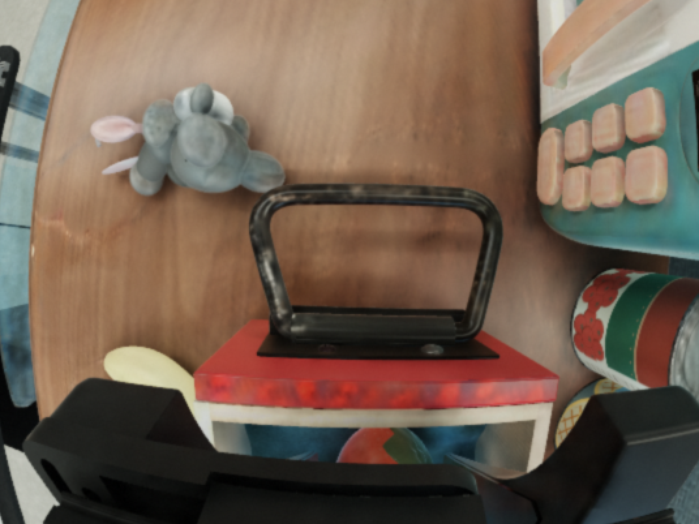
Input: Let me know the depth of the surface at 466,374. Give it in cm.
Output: 11.7 centimeters
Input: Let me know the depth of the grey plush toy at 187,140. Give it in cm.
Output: 14.9 centimeters
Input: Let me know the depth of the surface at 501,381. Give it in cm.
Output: 11.3 centimeters
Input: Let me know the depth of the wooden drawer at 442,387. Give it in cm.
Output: 11.3 centimeters
